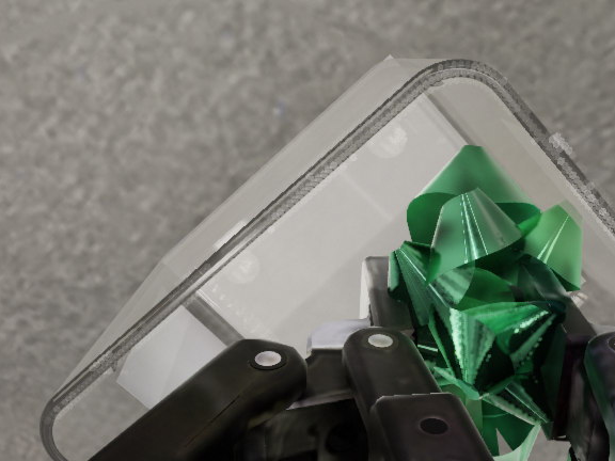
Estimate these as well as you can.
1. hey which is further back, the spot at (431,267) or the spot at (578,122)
Farther: the spot at (578,122)
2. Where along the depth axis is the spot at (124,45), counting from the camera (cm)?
18.4 cm or so.
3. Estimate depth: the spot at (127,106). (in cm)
The spot at (127,106) sits about 19.0 cm away.
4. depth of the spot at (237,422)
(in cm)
Close to 10.4 cm.
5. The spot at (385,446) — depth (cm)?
The camera is 9.5 cm from the spot at (385,446).
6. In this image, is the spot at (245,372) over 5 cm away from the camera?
Yes.
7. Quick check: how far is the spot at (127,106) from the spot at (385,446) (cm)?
It's about 12.4 cm.
